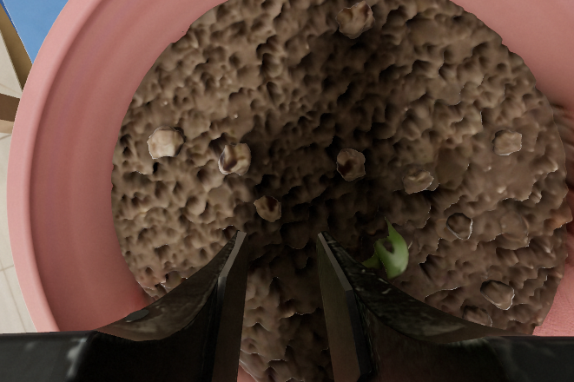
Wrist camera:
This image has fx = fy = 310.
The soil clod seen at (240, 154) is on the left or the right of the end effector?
left
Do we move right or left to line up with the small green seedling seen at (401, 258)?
right
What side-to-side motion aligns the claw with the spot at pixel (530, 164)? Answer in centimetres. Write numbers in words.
fifteen centimetres to the right
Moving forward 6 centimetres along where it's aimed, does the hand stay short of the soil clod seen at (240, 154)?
no
